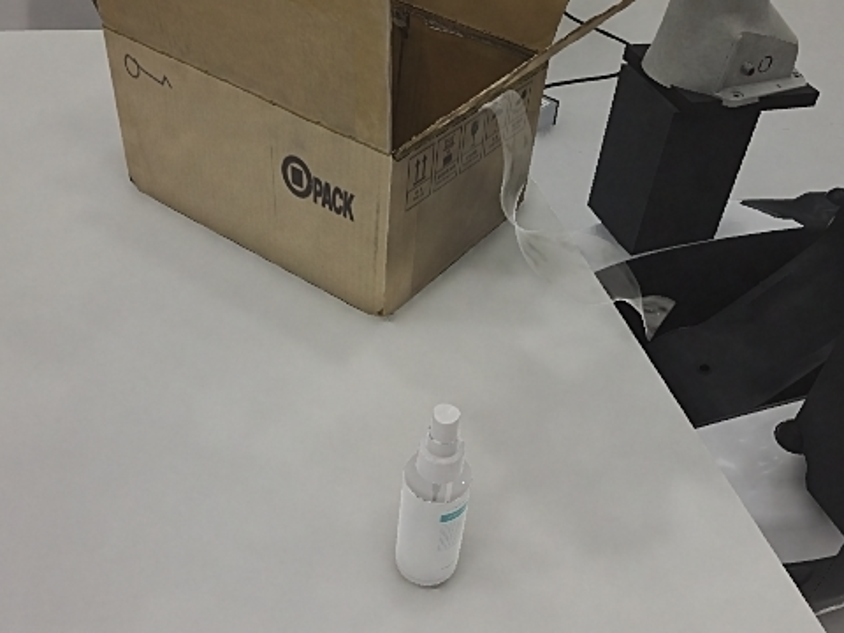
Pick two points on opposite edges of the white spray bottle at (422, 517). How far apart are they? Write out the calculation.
Real size: about 3.8 cm
Opposite edges: (399, 514), (463, 523)
Size in the image = sqrt((463 - 399)^2 + (523 - 514)^2) = 65 px
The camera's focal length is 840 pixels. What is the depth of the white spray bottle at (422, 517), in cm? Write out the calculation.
Distance from the camera = focal length * real size / size in the image = 840 * 3.8 / 65 = 49.1 cm
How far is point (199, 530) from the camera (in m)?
0.533
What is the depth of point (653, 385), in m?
0.679
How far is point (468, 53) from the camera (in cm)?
79.1
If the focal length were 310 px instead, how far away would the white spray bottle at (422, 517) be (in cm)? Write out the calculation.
Distance from the camera = focal length * real size / size in the image = 310 * 3.8 / 65 = 18.1 cm
